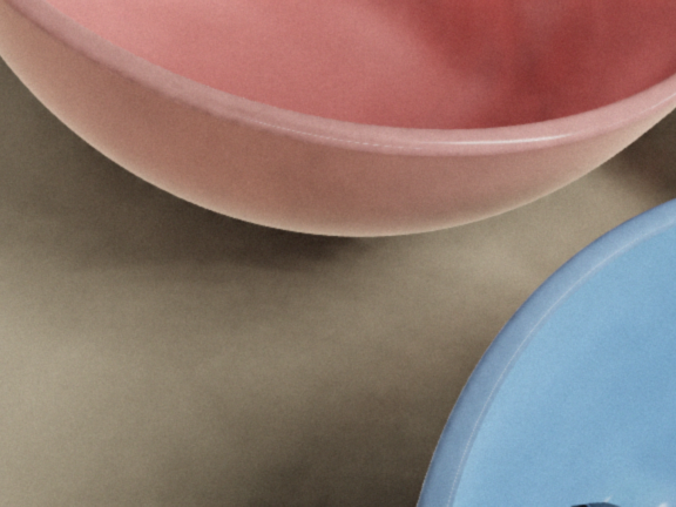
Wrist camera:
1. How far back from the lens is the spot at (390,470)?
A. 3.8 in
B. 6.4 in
B.
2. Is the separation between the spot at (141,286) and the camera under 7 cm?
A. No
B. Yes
A.
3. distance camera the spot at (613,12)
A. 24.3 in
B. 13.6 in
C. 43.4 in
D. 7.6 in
D.
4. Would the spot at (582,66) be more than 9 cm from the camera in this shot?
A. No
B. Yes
B.
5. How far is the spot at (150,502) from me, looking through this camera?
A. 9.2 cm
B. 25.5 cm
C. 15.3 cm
C.
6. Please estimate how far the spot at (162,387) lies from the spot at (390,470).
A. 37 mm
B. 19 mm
A.
